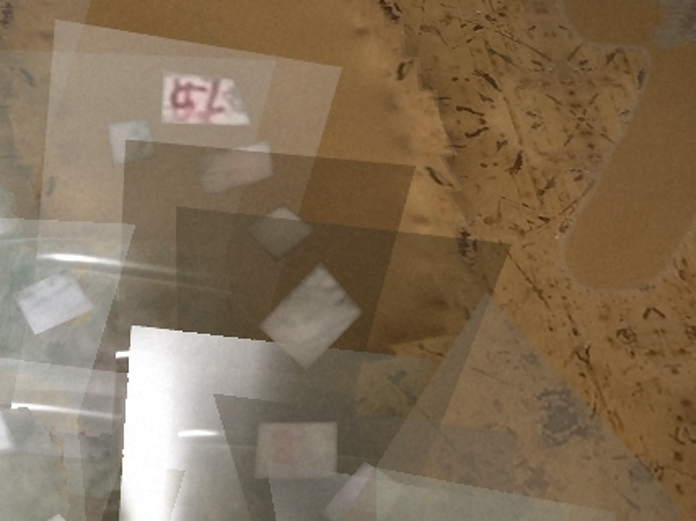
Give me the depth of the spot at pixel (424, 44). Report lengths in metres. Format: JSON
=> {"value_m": 1.33}
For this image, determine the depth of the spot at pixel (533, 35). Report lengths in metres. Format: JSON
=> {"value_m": 1.35}
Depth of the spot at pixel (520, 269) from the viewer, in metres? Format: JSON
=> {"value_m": 1.25}
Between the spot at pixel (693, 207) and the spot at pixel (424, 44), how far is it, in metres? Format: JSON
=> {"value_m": 0.13}
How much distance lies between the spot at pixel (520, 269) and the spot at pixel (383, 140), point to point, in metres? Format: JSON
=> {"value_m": 0.08}
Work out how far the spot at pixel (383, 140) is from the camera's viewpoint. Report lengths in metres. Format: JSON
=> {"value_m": 1.28}
